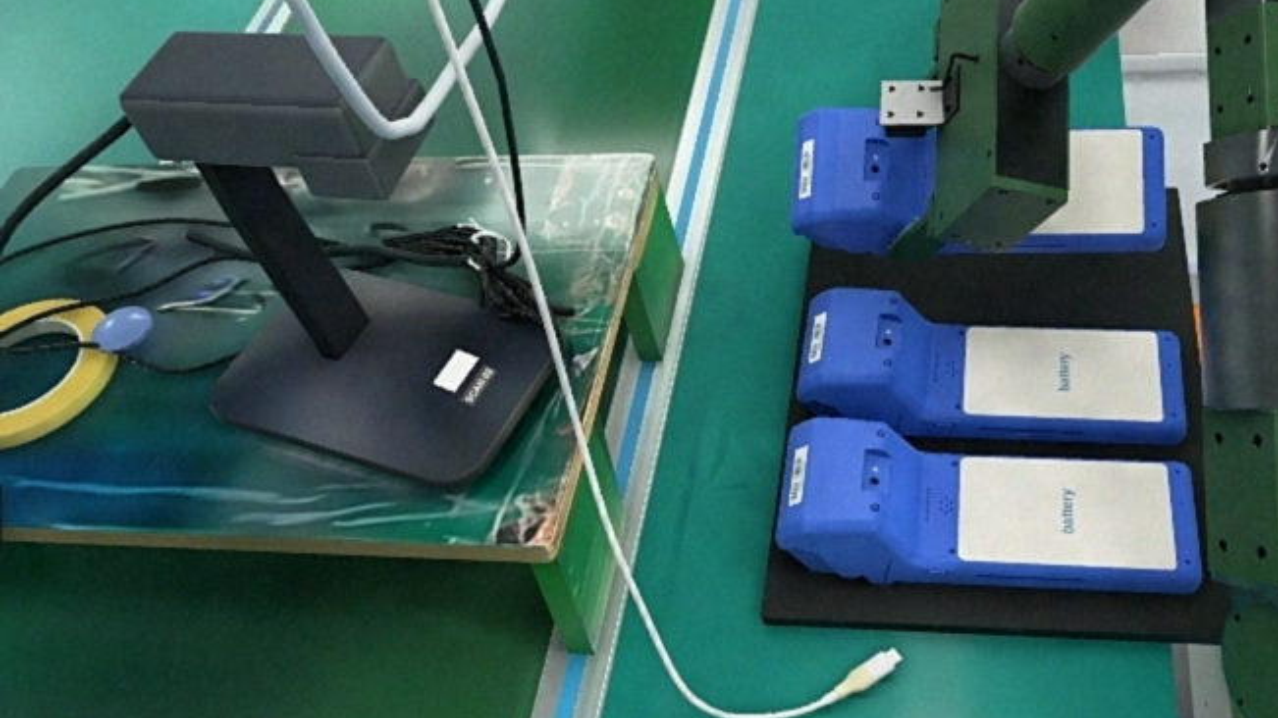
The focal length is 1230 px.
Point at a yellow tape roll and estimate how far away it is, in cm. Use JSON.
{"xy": [124, 338], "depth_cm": 72.2}
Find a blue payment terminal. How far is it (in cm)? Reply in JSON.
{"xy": [1015, 524], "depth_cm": 67.4}
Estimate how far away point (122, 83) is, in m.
1.13
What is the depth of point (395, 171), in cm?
52.1
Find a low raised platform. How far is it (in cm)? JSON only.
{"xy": [165, 442], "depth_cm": 68.6}
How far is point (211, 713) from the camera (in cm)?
70.5
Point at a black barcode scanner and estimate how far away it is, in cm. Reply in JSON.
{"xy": [342, 387], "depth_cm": 66.2}
